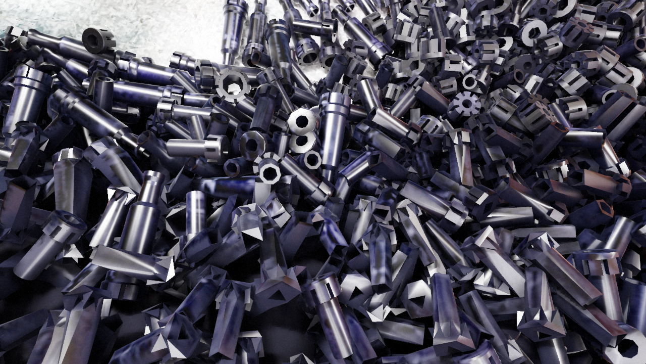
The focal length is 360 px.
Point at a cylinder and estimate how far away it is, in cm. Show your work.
Location: (322, 290)
Opposite edges: (315, 277), (346, 356)
Span in the image = √((346 − 315)² + (356 − 277)²) = 85 px
True span ≈ 4.0 cm
Distance = focal length × true span / span in the image = 360 × 4.0 / 85 = 16.9 cm
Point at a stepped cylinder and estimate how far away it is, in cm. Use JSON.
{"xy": [230, 41], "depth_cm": 33.4}
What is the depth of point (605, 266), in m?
0.177
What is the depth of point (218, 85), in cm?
24.8
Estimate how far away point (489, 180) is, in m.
0.252
